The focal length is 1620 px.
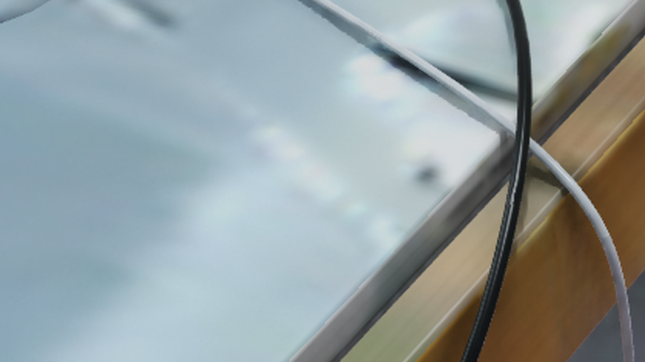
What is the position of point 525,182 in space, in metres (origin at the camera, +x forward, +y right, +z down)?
(0.489, 0.061, 0.000)

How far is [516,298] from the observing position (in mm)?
475

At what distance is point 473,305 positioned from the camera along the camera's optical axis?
1.514ft

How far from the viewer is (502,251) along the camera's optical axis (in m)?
0.460

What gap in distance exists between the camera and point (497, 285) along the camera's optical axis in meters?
0.456

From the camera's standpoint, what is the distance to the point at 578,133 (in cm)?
49.8

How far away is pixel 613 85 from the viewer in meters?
0.510

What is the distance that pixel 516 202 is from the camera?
1.532 ft

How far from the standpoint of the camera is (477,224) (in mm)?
482

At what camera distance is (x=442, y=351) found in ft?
1.499
